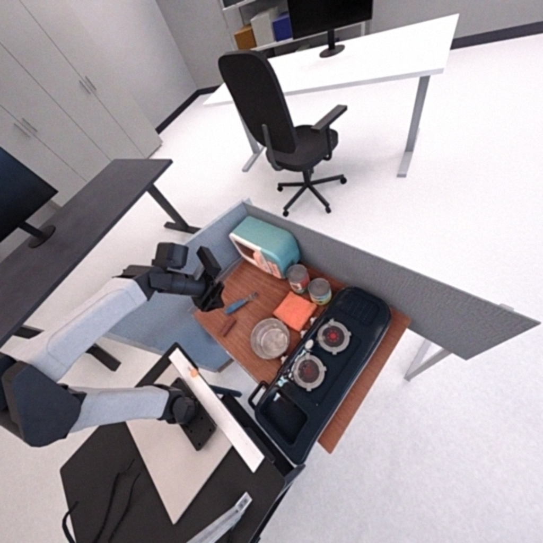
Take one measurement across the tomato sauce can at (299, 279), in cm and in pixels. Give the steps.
Physical size ≈ 10.0 cm
Opposite edges: (293, 265), (305, 292)
Size in pixels = √((305 − 293)² + (292 − 265)²) = 30 px
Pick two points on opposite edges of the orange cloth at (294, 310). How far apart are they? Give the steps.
Physical size ≈ 10.4 cm
Opposite edges: (282, 301), (307, 319)
Size in pixels = √((307 − 282)² + (319 − 301)²) = 31 px
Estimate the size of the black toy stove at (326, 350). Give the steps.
Physical size ≈ 44.6 cm
Opposite edges: (271, 439), (364, 290)
Size in pixels = √((364 − 271)² + (439 − 290)²) = 176 px
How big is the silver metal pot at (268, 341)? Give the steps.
Physical size ≈ 11.9 cm
Opposite edges: (269, 318), (269, 359)
Size in pixels = 359 − 318 = 41 px
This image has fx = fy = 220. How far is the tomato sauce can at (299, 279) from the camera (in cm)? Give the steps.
Depth = focal length × physical size ÷ size in pixels = 220 × 10.0 ÷ 30 = 73.3 cm
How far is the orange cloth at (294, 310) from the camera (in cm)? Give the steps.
Depth = focal length × physical size ÷ size in pixels = 220 × 10.4 ÷ 31 = 73.8 cm
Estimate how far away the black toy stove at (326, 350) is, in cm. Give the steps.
Depth = focal length × physical size ÷ size in pixels = 220 × 44.6 ÷ 176 = 55.8 cm
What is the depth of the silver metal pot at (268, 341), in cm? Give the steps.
Depth = focal length × physical size ÷ size in pixels = 220 × 11.9 ÷ 41 = 63.9 cm
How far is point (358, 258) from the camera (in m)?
0.574
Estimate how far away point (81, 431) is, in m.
1.485
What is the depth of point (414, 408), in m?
1.061
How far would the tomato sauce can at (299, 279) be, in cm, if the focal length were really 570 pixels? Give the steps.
Depth = focal length × physical size ÷ size in pixels = 570 × 10.0 ÷ 30 = 190.0 cm
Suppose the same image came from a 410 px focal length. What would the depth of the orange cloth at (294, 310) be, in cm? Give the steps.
Depth = focal length × physical size ÷ size in pixels = 410 × 10.4 ÷ 31 = 137.5 cm
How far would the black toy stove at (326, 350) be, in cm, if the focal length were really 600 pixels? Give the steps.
Depth = focal length × physical size ÷ size in pixels = 600 × 44.6 ÷ 176 = 152.0 cm
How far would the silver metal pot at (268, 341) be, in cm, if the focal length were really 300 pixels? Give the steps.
Depth = focal length × physical size ÷ size in pixels = 300 × 11.9 ÷ 41 = 87.1 cm
